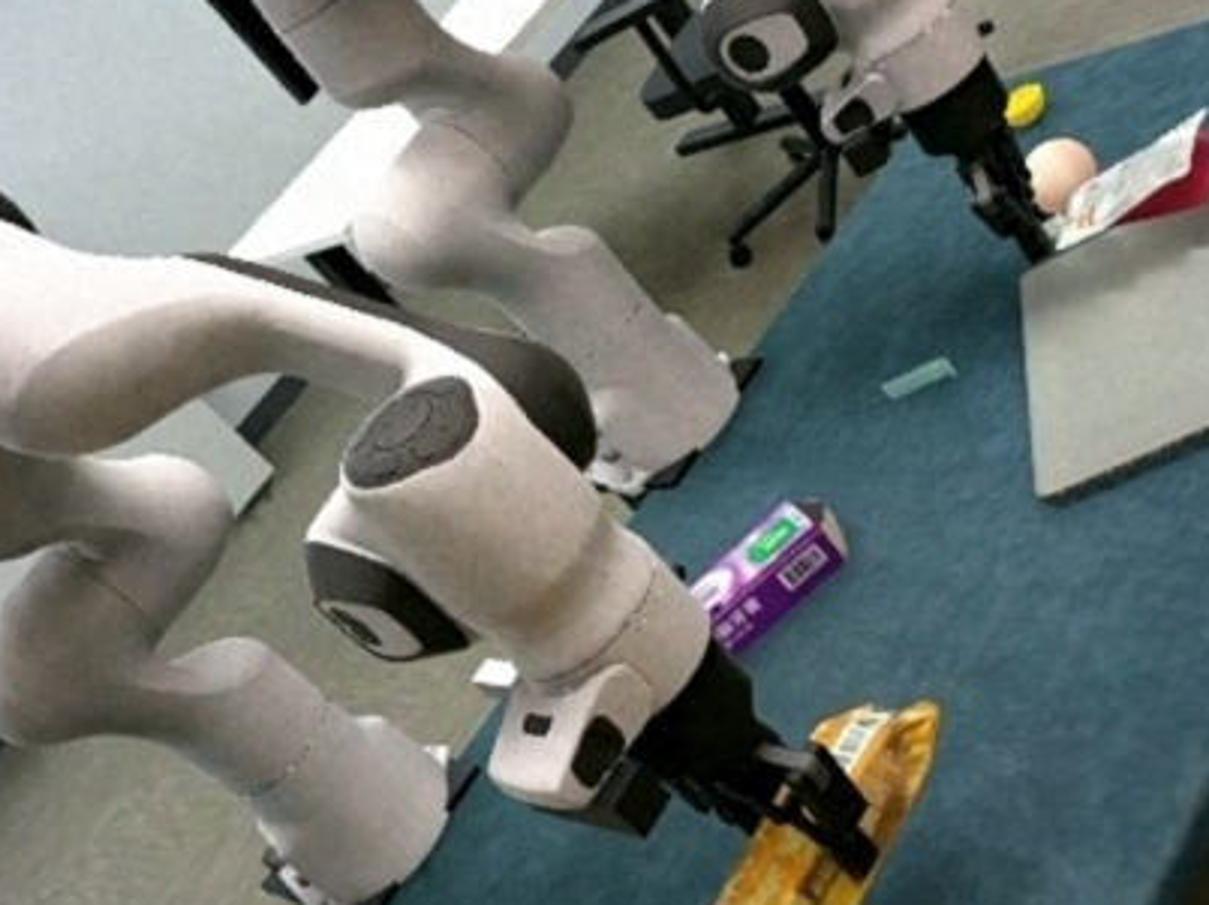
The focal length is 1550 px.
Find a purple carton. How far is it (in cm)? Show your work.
Position in the image: (816, 542)
Endpoints: (742, 541), (798, 604)
Size in pixels = sqrt((798 - 742)^2 + (604 - 541)^2) = 84 px
Physical size ≈ 7.0 cm
Depth = focal length * physical size / size in pixels = 1550 * 7.0 / 84 = 129.2 cm
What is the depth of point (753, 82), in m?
1.15
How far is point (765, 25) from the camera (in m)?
1.10
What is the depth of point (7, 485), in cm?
105.5
